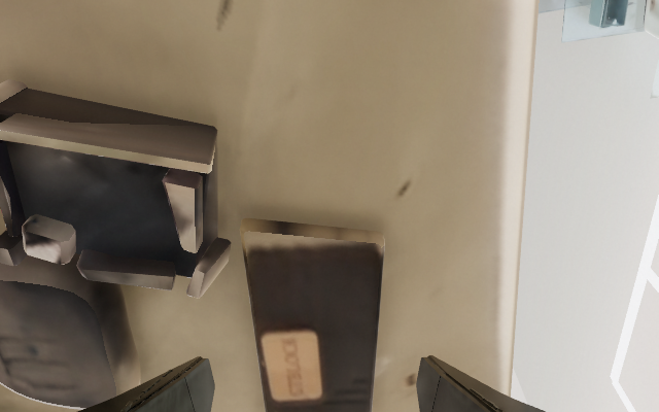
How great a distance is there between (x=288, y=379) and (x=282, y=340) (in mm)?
17

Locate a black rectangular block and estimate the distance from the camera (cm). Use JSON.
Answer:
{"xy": [306, 330], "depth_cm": 12.8}

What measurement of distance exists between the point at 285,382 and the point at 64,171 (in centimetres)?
8.4

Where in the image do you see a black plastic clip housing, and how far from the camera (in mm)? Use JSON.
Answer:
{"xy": [111, 177], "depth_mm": 93}

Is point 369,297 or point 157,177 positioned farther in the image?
point 369,297

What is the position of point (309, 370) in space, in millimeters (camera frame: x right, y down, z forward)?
(-6, 46, 137)

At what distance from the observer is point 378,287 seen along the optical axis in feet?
0.392

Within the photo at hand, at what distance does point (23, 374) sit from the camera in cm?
13.1

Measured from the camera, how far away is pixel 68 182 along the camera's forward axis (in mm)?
94

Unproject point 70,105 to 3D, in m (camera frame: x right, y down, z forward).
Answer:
(-0.049, -0.019, 0.092)

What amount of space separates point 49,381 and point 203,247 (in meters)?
0.067

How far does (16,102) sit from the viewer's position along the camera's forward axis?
89 mm

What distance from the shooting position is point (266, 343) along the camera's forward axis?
131 millimetres

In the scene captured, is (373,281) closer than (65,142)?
No

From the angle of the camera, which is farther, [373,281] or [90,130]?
[373,281]

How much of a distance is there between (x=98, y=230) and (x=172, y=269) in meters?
0.017

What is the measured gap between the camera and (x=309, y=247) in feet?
0.369

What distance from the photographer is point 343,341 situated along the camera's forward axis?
0.130 meters

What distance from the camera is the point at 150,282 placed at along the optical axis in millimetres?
101
